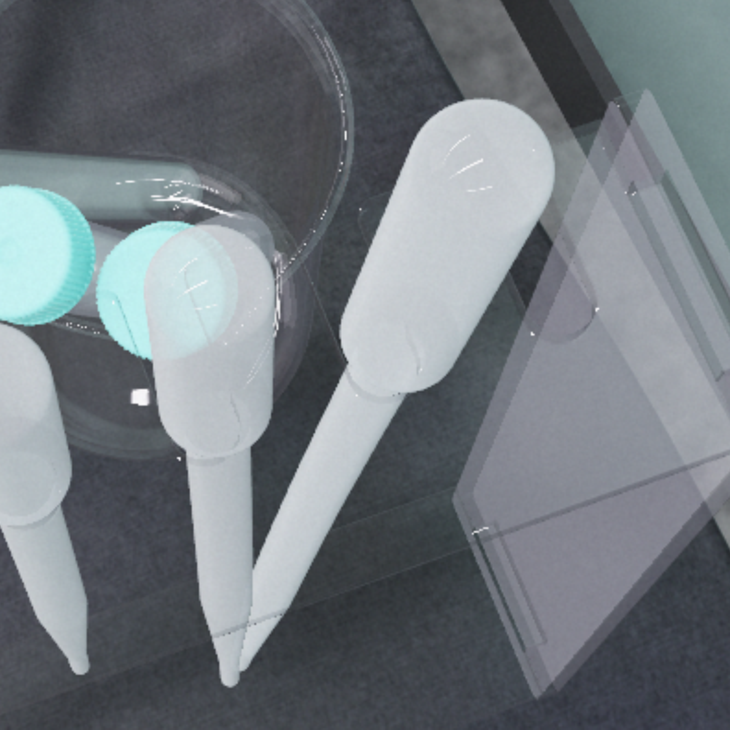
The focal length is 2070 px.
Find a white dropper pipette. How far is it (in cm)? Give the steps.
Location: (187, 294)
Endpoints: (149, 341), (274, 341)
Apparent span = 274 − 149 = 125 px
Real span ≈ 1.3 cm
Depth = focal length × real span / apparent span = 2070 × 1.3 / 125 = 21.5 cm
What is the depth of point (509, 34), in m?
1.285
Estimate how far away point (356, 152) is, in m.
0.451
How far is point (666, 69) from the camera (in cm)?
110.9
